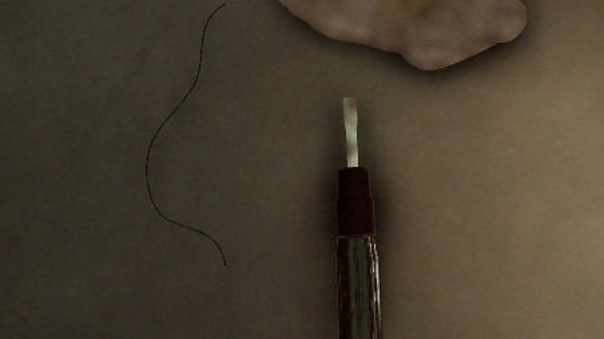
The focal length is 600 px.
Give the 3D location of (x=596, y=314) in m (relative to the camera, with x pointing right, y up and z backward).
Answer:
(0.088, -0.043, -0.171)

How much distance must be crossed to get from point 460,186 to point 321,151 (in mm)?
44

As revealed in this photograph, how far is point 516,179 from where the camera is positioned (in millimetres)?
180

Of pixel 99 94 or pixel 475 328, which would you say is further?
pixel 99 94

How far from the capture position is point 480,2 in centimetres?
18.0

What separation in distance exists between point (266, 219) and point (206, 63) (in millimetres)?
53

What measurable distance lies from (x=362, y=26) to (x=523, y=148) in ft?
0.20

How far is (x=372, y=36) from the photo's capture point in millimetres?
187

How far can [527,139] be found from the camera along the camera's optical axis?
0.18 metres

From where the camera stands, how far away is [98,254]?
7.29 inches

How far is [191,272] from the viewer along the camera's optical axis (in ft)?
0.60

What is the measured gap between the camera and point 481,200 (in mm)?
180

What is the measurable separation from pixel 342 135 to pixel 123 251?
0.07 meters

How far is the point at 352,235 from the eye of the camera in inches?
6.69

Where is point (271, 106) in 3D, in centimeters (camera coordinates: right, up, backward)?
(-0.9, 2.0, -19.0)
